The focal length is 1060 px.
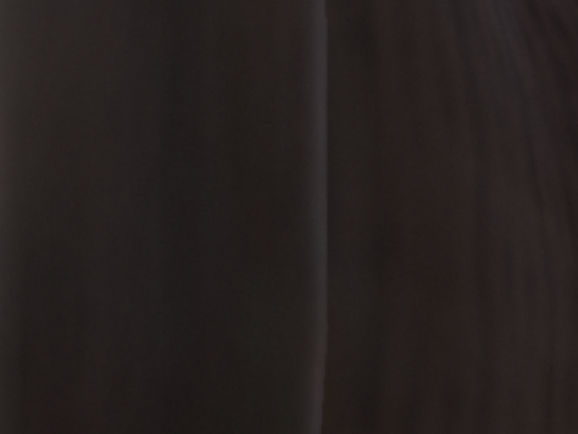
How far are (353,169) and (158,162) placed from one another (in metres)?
0.044

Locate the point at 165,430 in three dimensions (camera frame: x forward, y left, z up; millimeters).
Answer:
(83, 10, -17)

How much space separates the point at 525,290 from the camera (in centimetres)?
17.8

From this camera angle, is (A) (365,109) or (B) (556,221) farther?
(B) (556,221)

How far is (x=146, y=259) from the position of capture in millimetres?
81

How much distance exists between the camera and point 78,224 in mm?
81

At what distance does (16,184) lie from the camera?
8.1 centimetres

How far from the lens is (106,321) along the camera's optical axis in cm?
8.1

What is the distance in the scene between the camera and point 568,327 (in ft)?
0.671

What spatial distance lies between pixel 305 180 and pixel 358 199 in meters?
0.032

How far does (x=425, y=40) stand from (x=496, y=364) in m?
0.053

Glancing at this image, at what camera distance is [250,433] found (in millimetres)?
87

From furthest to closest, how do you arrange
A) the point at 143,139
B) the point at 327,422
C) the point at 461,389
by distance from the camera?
the point at 461,389
the point at 327,422
the point at 143,139

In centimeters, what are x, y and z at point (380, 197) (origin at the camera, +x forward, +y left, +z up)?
(12.6, -1.1, 0.2)

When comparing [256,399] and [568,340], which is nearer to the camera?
[256,399]

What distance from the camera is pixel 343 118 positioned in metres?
0.119

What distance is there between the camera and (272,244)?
3.40 inches

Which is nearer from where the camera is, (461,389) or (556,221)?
(461,389)

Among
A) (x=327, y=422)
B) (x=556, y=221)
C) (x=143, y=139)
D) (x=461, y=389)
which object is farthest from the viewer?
(x=556, y=221)

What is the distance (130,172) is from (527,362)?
0.115 metres

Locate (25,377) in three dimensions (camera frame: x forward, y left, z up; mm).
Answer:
(82, 20, -13)

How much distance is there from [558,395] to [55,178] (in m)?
0.141
